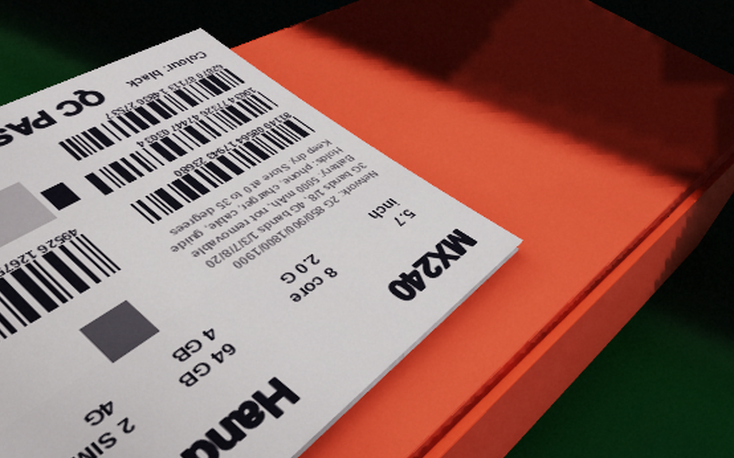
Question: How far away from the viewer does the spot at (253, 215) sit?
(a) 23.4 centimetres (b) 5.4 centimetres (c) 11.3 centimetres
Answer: c

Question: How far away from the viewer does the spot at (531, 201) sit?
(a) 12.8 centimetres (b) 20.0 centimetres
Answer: a

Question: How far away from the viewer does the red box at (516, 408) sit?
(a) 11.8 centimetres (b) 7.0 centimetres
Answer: a

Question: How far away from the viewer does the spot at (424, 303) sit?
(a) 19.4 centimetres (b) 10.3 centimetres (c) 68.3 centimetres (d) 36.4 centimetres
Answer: b

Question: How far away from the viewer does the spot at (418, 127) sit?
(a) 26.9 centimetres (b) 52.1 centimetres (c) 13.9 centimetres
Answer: c

